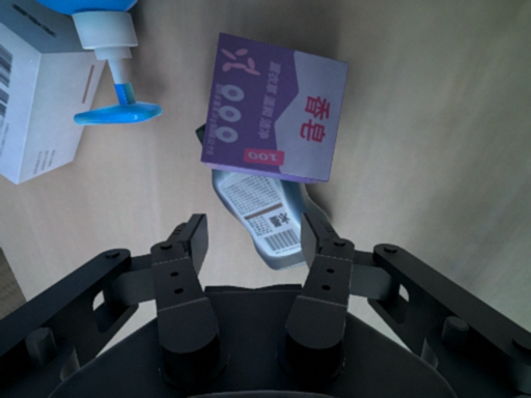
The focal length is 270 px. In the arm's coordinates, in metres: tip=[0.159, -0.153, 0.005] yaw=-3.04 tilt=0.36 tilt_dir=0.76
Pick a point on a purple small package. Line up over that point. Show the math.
Purple small package: pixel (259, 90)
Where the gripper would land: (273, 193)
Error right in the picture ≈ -0.004 m
Error up in the picture ≈ 0.070 m
Picture right, in the arm's axes = (cos(yaw), sin(yaw)) = (cos(-3.04), sin(-3.04)) = (-0.995, -0.101)
Picture up, in the arm's axes = (-sin(yaw), cos(yaw)) = (0.101, -0.995)
Move = error right * picture right + error up * picture up = -0.004 * (-0.995, -0.101) + 0.070 * (0.101, -0.995) = (0.011, -0.069) m
Target = tip + move = (0.159, -0.153) + (0.011, -0.069) = (0.170, -0.222) m
Length of the move = sqrt(0.011^2 + (-0.069)^2) = 0.070 m
Lined up already (within 0.02 m)? 0.070 >= 0.02, so no
